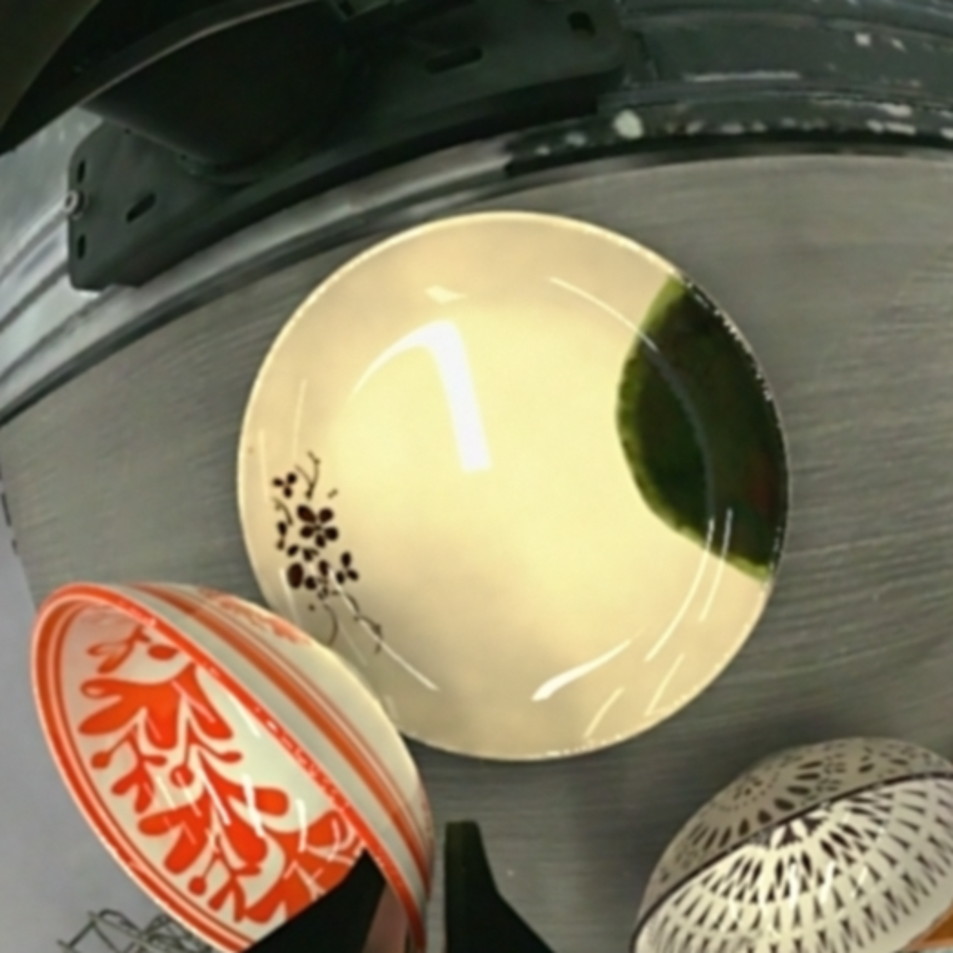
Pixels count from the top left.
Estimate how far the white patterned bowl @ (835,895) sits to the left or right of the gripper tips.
Looks like 14.5cm to the right.
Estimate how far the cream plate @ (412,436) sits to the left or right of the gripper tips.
Looks like 0.4cm to the left.
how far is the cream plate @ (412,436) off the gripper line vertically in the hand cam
It's 10.3cm up.
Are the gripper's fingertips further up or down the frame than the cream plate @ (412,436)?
In the frame, the gripper's fingertips appear further down.
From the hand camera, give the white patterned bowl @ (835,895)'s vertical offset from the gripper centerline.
A correction of 6.0cm down.
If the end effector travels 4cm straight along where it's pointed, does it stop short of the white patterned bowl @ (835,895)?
no
